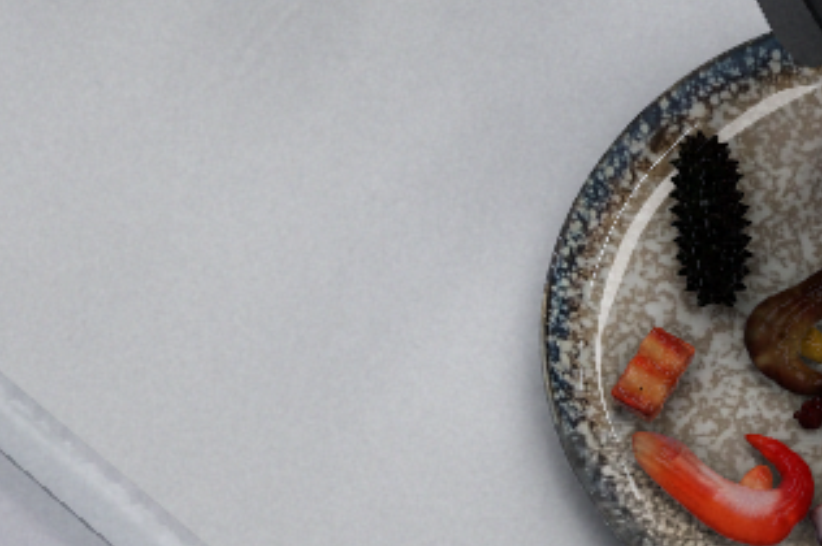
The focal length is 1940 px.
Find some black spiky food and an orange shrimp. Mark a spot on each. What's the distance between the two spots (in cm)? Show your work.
Black spiky food: pixel (706, 258), depth: about 81.0 cm
Orange shrimp: pixel (781, 510), depth: about 77.7 cm
Offset across the image: about 10.4 cm
Depth offset = 81.0 - 77.7 = 3.3 cm
Total distance = sqrt(offset across the image^2 + depth offset^2) = sqrt(10.4^2 + 3.3^2) = 10.9 cm
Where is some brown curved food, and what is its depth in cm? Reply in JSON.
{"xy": [779, 328], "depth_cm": 79.9}
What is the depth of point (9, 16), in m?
0.970
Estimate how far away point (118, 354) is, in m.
0.898
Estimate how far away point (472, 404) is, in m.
0.849
